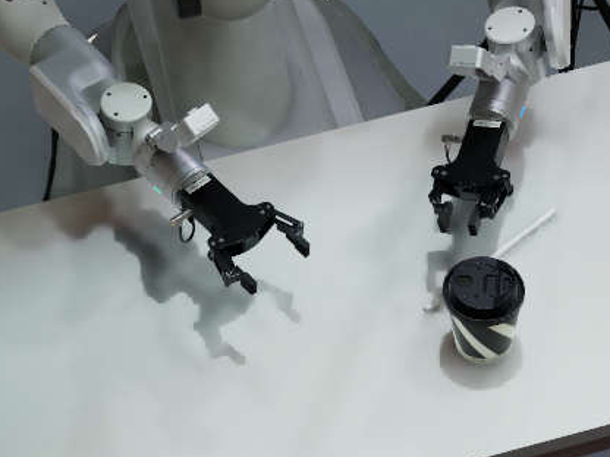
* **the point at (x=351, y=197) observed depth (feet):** 8.8
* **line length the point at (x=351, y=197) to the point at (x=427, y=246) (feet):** 0.4
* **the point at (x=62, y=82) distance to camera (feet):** 8.6
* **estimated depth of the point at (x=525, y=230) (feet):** 8.6
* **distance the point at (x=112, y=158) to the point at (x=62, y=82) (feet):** 0.3
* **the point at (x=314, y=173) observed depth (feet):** 8.9
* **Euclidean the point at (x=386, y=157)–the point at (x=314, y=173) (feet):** 0.3
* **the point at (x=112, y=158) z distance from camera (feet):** 8.6
